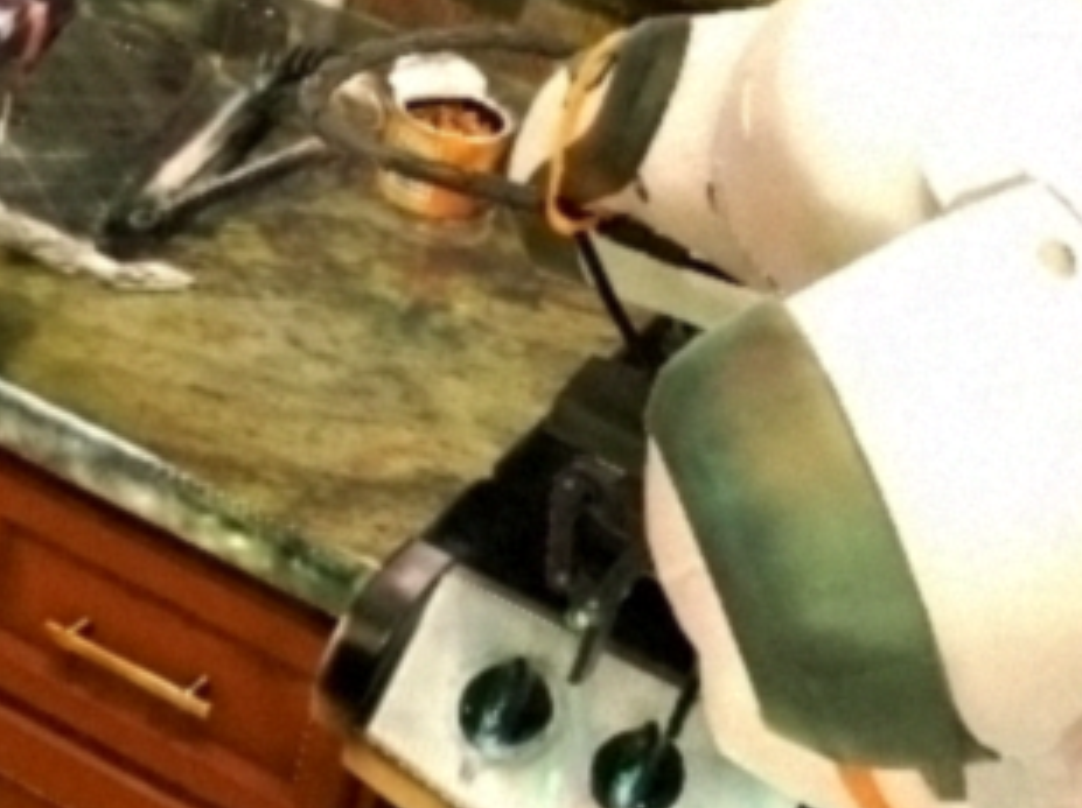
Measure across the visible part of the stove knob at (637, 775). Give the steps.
Actual size ≈ 4.8 cm
Opposite edges: (595, 797), (682, 754)
Apparent size = sqrt((682 - 595)^2 + (797 - 754)^2) = 97 px
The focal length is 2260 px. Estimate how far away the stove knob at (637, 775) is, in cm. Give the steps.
Distance from the camera = focal length * actual size / apparent size = 2260 * 4.8 / 97 = 111.8 cm
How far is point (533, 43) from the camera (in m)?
0.938
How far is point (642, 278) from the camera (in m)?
0.875
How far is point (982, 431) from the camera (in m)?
0.460
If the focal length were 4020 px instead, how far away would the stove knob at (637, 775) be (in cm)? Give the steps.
Distance from the camera = focal length * actual size / apparent size = 4020 * 4.8 / 97 = 198.9 cm
